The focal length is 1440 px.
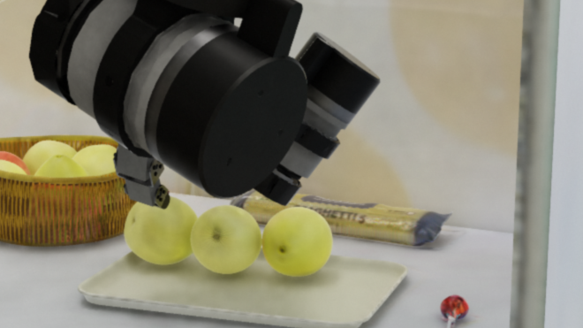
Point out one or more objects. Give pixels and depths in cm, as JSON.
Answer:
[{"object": "yellow-green fruit", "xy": [238, 235], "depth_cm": 149.2}, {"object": "red lollipop", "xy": [456, 305], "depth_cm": 139.2}]

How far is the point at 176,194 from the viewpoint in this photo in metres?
1.881

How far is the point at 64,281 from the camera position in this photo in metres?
1.513

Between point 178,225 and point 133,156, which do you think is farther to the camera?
point 178,225

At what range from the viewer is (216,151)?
0.854 m

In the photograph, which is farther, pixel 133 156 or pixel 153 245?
pixel 153 245

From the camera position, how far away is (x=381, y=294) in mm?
1466

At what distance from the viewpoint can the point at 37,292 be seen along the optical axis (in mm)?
1477

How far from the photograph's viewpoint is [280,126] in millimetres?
896

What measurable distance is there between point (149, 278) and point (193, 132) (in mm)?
690

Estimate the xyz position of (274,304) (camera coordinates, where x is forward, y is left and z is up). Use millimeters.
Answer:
(1434, 17, -140)

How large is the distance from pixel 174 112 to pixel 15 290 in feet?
2.253

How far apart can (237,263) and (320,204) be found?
9.31 inches

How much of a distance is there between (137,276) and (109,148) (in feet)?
0.954

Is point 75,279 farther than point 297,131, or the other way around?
point 75,279

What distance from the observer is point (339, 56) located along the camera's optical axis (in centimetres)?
115.1

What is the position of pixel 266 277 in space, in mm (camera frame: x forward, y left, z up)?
(1522, 27, -120)

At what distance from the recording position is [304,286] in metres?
1.493
